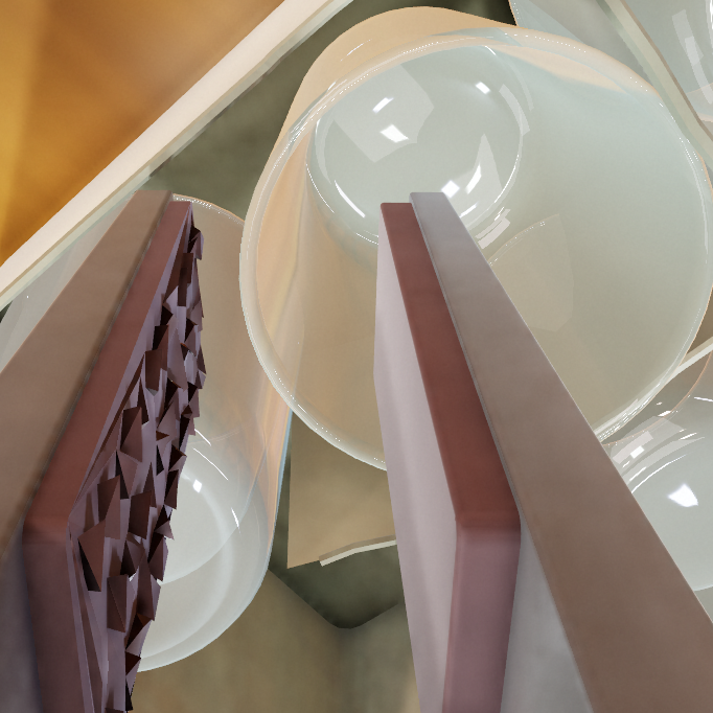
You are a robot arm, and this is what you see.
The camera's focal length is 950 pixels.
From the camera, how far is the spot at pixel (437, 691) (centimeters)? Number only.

5.1

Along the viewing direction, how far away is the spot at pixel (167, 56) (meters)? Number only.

0.153

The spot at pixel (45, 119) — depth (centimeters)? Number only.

15.6

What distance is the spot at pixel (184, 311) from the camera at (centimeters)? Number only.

8.4

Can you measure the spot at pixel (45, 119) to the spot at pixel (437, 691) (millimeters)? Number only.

132

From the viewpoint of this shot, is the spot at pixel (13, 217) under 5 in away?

No.

